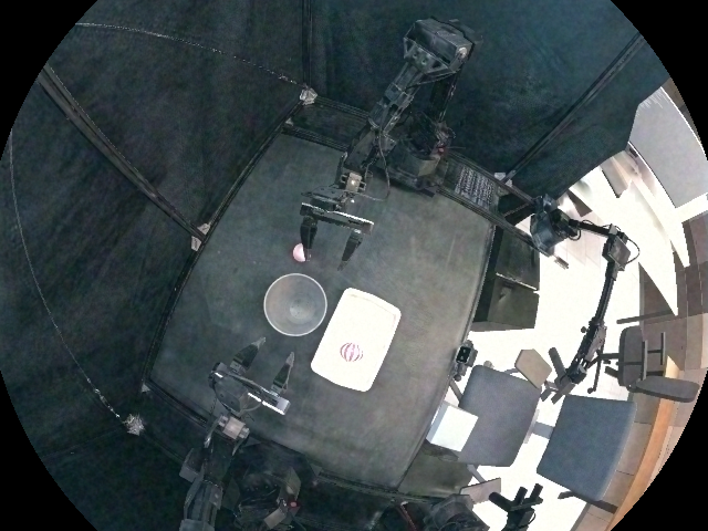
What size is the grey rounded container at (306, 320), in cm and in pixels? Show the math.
Actual span ≈ 12.6 cm
Endpoints: (272, 327), (317, 282)
Span in the image = √((317 - 272)² + (327 - 282)²) = 64 px
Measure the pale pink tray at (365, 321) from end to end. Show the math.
Actual span ≈ 22.6 cm
Endpoints: (337, 383), (376, 296)
Span in the image = √((376 - 337)² + (383 - 296)²) = 95 px
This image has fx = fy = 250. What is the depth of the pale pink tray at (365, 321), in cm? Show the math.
Distance = focal length · actual span / span in the image = 250 · 22.6 / 95 = 59.5 cm
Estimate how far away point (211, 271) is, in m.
0.58
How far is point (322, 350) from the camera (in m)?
0.56
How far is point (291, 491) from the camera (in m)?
0.37
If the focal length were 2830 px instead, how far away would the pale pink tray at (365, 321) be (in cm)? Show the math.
Distance = focal length · actual span / span in the image = 2830 · 22.6 / 95 = 673.2 cm
